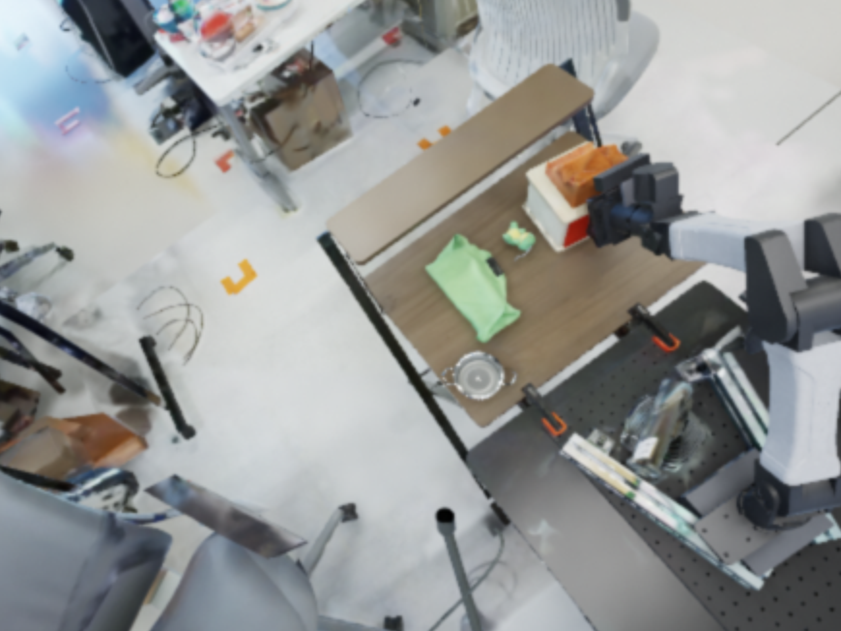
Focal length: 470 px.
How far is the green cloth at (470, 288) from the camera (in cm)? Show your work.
True span ≈ 13.0 cm
Endpoints: (452, 302), (499, 267)
Apparent span = √((499 − 452)² + (302 − 267)²) = 59 px
Distance from the camera = focal length × true span / apparent span = 470 × 13.0 / 59 = 103.6 cm
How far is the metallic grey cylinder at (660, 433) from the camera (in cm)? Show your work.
True span ≈ 13.8 cm
Endpoints: (649, 395), (673, 472)
Apparent span = √((673 − 649)² + (472 − 395)²) = 81 px
Distance from the camera = focal length × true span / apparent span = 470 × 13.8 / 81 = 80.1 cm
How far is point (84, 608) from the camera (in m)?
0.971
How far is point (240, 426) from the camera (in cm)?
184.1
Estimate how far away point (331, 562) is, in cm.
159.1
